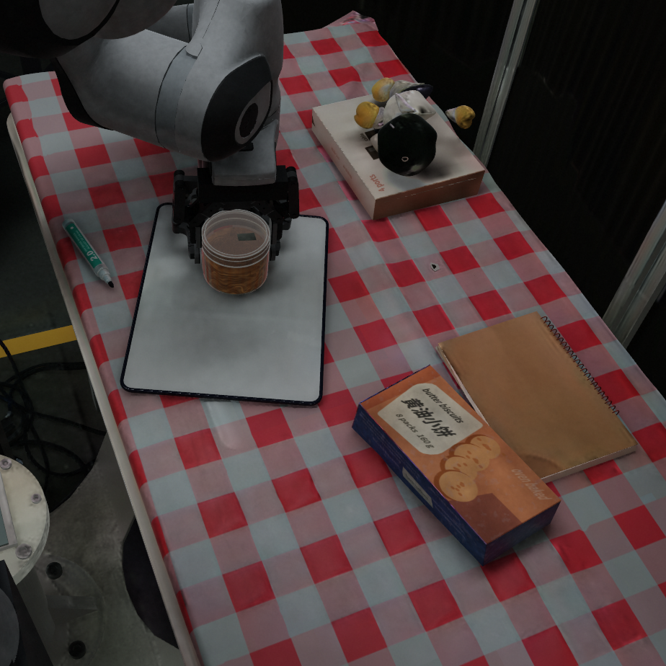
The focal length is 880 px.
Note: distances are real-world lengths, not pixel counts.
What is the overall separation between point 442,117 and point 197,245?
1.648 ft

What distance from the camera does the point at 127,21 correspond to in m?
0.57

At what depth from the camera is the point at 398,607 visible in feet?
2.82

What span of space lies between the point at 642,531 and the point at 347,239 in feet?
1.67

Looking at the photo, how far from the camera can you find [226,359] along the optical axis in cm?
101.8

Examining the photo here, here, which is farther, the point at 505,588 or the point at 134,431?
the point at 134,431

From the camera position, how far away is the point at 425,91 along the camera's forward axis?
4.060 ft

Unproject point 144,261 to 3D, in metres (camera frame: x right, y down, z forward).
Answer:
(-0.237, -0.090, 1.106)

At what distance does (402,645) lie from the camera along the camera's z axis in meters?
0.84

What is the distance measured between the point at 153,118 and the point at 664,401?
67.4cm

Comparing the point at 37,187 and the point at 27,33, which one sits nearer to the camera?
the point at 27,33

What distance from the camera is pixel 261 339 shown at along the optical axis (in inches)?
40.95

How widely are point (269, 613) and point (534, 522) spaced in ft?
0.92

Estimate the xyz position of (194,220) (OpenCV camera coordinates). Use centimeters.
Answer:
(-15.7, -12.8, 100.5)

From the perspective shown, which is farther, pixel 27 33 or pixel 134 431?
pixel 134 431

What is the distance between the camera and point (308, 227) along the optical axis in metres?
1.16

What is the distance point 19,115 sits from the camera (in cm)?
125.4
